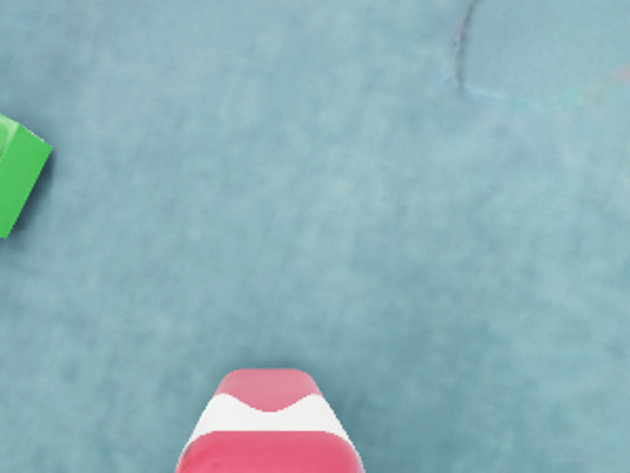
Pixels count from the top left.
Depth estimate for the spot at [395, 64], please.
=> 30.0 centimetres
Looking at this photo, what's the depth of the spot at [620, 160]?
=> 30.8 centimetres
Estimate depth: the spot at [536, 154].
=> 30.3 centimetres
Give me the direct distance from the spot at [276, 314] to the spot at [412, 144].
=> 13.2 centimetres
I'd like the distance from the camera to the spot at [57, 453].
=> 24.3 centimetres
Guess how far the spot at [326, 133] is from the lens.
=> 29.0 centimetres
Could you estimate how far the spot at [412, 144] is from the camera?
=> 29.5 centimetres
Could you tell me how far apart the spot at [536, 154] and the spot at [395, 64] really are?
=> 10.1 centimetres
